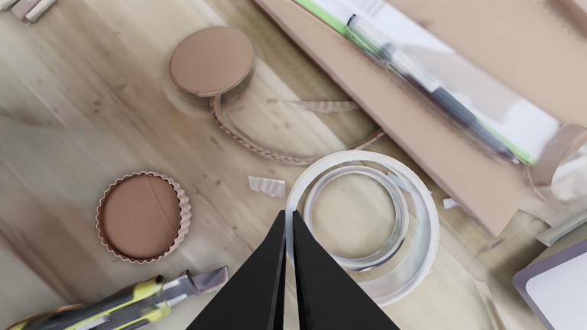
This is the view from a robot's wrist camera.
To center on the round brown tray @ <142, 227>, the arm must translate left.
With the gripper as reference, the plain brown disc @ <207, 51> sits to the left.
Aligning the claw with the brown corrugated strip @ <216, 106> in the gripper frame takes 61 mm to the left and 53 mm up.
Looking down the gripper's axis, the fingertips are behind the brown corrugated strip @ <216, 106> by 79 mm.
The axial distance from the jaws to the round brown tray @ <142, 227> is 33 mm.
Per the wrist feed, pointing the jaws at the round brown tray @ <142, 227> needs a move down.
